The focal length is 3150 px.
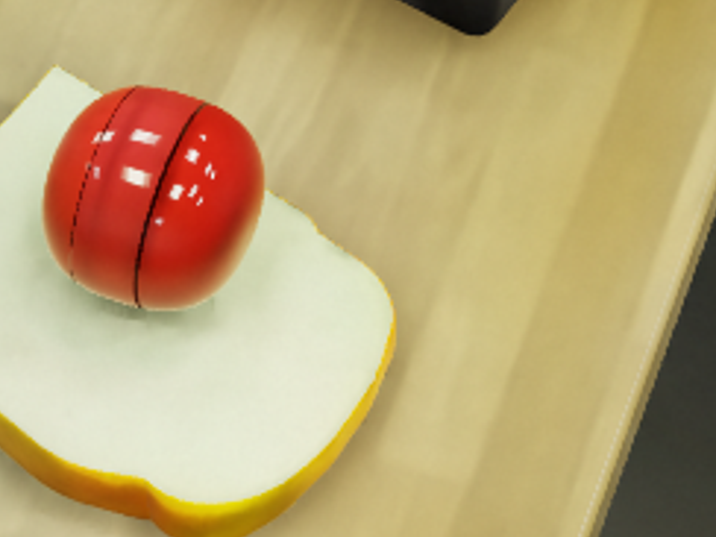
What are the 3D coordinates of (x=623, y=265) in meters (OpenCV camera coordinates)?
(0.074, -0.001, 0.882)

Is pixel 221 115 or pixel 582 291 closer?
pixel 221 115

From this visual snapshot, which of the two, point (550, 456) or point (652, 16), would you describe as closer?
point (550, 456)

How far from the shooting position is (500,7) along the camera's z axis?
0.920 meters

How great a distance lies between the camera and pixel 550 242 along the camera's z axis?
0.886 m

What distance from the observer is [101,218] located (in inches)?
31.70

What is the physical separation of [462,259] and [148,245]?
112 mm

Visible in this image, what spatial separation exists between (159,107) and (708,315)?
0.972 metres

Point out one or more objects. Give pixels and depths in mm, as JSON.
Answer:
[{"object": "red tomato", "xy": [139, 159], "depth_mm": 804}]

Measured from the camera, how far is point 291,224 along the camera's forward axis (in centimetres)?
86.4

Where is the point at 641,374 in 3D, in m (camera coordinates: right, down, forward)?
(0.077, 0.029, 0.862)

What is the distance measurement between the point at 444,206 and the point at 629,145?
0.193 ft

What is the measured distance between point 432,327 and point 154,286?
0.092m

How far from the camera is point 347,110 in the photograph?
90.8 cm

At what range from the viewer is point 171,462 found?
2.683ft

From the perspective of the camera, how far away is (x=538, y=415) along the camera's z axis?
33.56 inches

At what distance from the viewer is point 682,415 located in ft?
5.621
